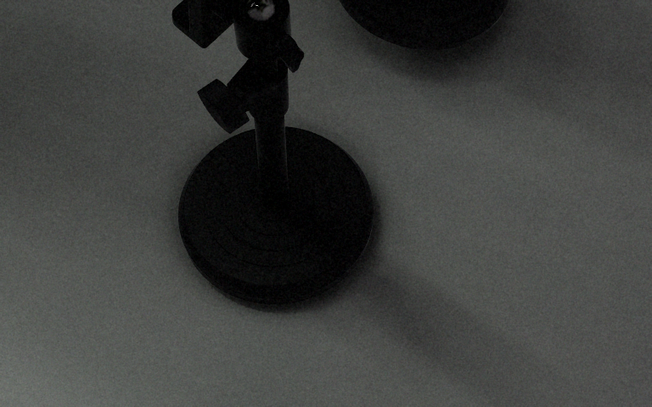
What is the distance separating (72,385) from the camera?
77.9 cm

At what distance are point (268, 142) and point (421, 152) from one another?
138 millimetres

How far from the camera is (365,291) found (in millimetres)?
803

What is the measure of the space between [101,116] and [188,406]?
199 mm

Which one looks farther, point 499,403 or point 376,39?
point 376,39

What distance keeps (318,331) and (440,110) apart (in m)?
0.17

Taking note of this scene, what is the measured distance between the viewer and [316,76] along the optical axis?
0.88m

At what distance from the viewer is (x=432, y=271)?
80.8 centimetres

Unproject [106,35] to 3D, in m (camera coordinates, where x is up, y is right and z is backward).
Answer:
(0.107, -0.140, -0.893)

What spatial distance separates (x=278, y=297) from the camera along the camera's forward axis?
2.592 feet

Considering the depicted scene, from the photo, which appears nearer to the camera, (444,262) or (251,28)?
(251,28)

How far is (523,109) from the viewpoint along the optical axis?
33.87 inches

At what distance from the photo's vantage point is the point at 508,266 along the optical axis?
0.81m

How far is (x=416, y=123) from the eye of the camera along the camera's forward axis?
857 millimetres

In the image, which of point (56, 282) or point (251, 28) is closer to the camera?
point (251, 28)

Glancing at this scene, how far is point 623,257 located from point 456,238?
9.7 cm

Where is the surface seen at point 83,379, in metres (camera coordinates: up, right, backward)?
(-0.098, -0.135, -0.780)

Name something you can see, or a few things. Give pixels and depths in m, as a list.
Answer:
- black phone stand [244, 193]: 0.811 m
